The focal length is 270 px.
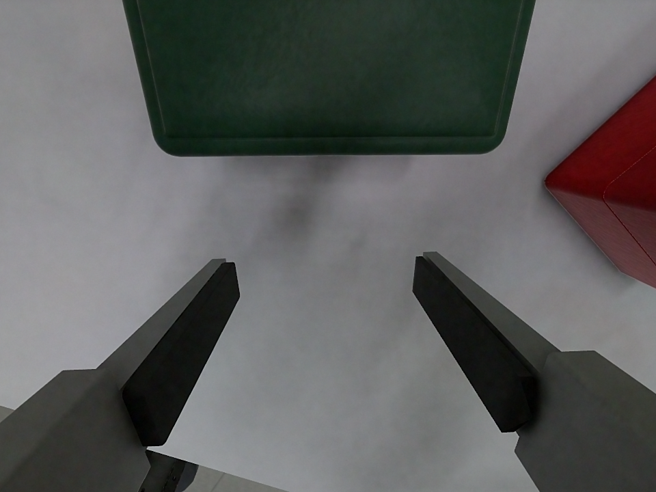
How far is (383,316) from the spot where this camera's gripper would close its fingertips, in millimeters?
126

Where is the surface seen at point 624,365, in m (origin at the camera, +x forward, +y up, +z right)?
(0.220, -0.097, 0.242)

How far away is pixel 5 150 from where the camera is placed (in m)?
0.14

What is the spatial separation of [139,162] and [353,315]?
0.542 feet

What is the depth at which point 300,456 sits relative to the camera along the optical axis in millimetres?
251

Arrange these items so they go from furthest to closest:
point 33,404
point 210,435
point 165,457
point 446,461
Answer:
point 165,457 > point 446,461 > point 210,435 > point 33,404

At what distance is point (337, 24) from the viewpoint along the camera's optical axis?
6.3 cm

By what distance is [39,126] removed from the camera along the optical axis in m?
0.14

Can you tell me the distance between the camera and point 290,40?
6.4cm

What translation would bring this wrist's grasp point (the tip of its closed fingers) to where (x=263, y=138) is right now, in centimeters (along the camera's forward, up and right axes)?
(-0.8, 4.0, -1.7)

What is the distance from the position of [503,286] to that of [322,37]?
0.19 m

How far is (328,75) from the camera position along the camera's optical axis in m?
0.07

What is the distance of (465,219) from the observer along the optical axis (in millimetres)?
169

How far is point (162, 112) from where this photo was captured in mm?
70

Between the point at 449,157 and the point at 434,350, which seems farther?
the point at 434,350

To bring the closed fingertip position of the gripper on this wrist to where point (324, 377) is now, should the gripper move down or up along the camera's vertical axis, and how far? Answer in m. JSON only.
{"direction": "down", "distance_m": 0.097}

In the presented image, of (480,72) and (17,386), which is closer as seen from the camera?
(480,72)

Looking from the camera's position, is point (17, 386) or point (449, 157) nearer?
point (449, 157)

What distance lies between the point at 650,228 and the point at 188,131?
0.619ft

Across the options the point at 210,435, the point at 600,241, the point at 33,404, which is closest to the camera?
the point at 33,404

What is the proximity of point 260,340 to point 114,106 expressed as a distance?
0.554 feet

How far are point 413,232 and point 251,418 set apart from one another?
8.22 inches

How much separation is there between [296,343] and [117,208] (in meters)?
0.15

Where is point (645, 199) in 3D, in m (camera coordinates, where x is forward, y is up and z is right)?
(0.110, 0.019, 0.130)

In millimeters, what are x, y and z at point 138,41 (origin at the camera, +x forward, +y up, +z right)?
(65, 51, -47)

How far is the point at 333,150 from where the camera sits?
0.254ft

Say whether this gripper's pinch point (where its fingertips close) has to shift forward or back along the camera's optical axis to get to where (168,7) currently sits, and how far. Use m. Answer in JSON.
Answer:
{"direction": "back", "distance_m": 0.021}
